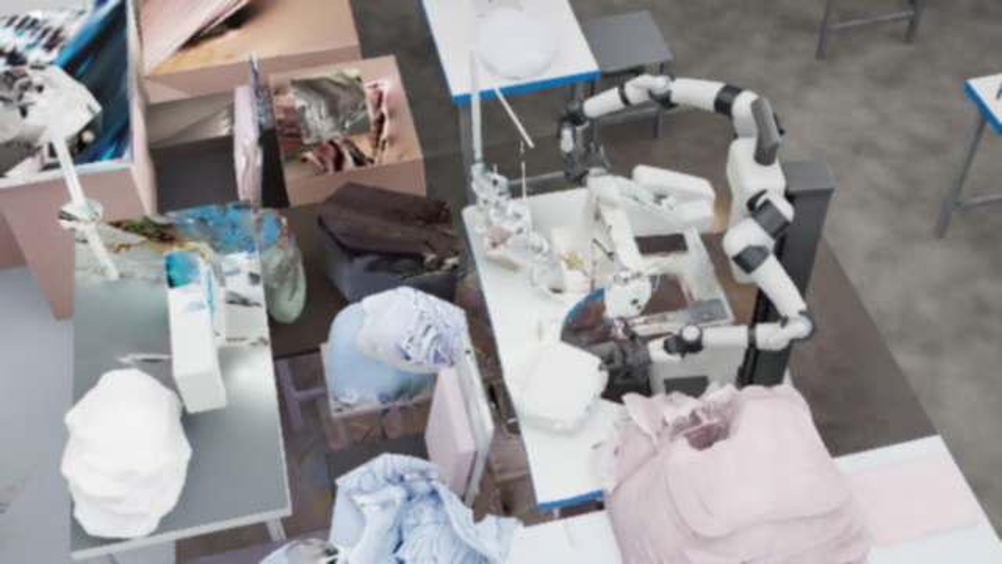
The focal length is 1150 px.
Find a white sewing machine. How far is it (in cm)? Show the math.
Location: (627, 213)
Endpoints: (625, 178), (651, 333)
Apparent span = √((651 − 625)² + (333 − 178)²) = 157 px
True span ≈ 47.8 cm
Depth = focal length × true span / apparent span = 1150 × 47.8 / 157 = 350.1 cm
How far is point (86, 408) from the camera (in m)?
3.02
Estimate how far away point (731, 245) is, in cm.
294.6
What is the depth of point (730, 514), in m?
2.63
